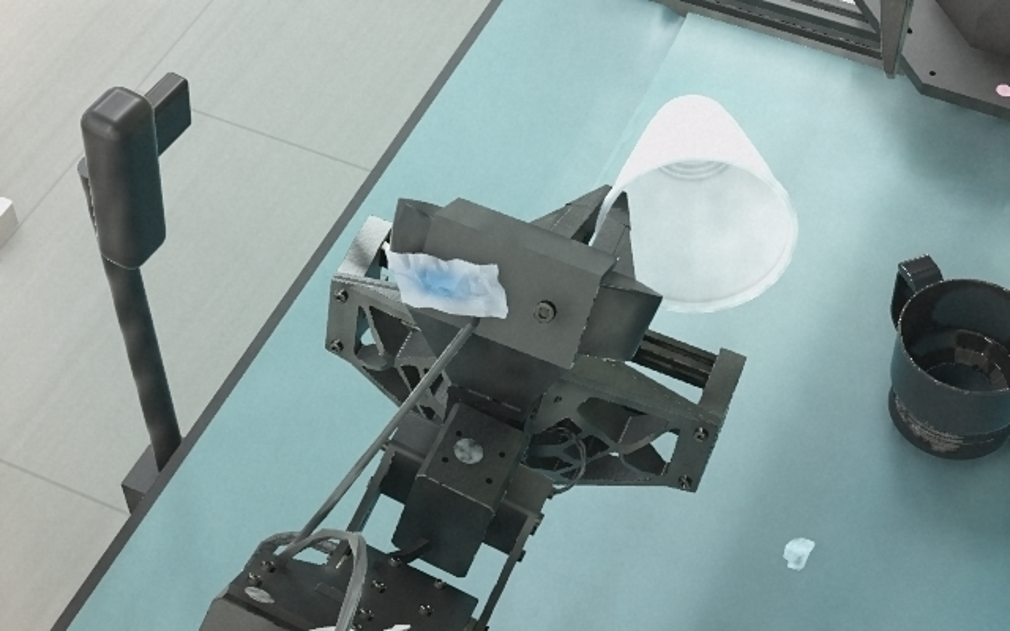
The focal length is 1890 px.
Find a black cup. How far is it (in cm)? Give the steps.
Location: (922, 294)
Opposite edges: (949, 279), (949, 460)
Apparent size = 460 - 279 = 181 px
Actual size ≈ 9.1 cm
Depth = focal length × actual size / apparent size = 1890 × 9.1 / 181 = 95.0 cm
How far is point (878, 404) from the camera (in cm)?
97.7
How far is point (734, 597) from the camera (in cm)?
90.6
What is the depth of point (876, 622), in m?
0.896
